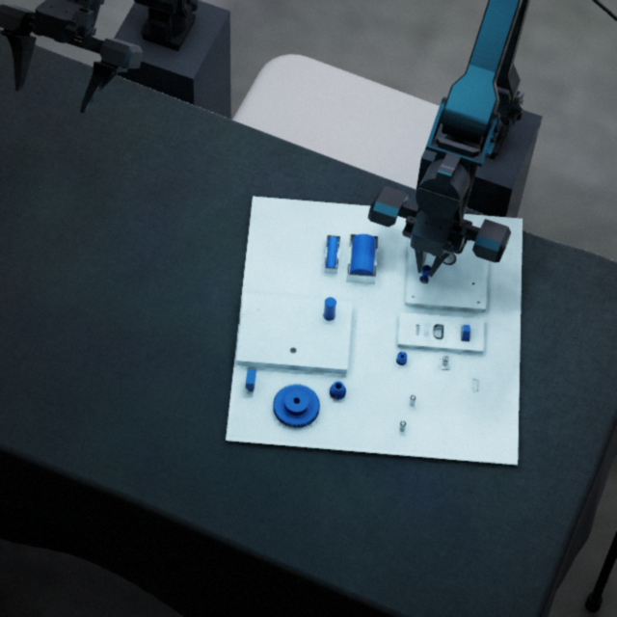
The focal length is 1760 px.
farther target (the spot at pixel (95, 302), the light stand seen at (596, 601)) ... light stand seen at (596, 601)
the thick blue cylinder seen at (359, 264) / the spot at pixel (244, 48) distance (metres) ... 1.3
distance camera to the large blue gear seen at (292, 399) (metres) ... 2.3
